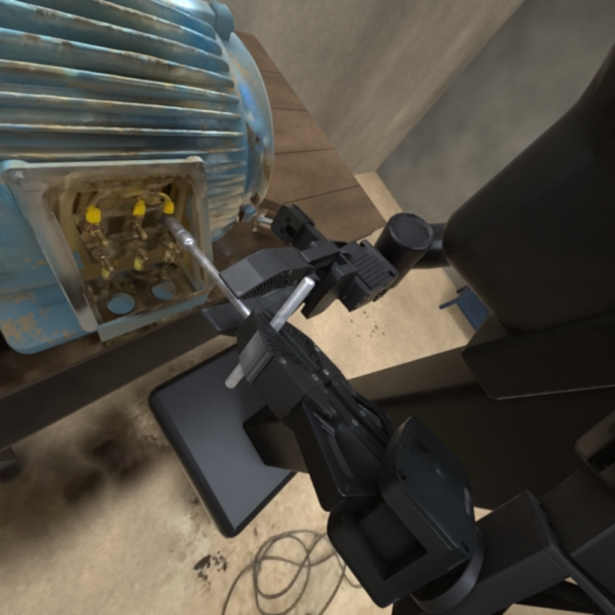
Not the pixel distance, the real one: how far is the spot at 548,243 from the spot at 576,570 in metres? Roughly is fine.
0.19 m.

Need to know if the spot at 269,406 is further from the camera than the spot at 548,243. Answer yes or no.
No.

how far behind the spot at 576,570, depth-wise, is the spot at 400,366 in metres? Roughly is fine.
0.42 m.

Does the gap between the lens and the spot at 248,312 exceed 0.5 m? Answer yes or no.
No.

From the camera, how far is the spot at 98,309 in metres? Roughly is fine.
0.29 m.

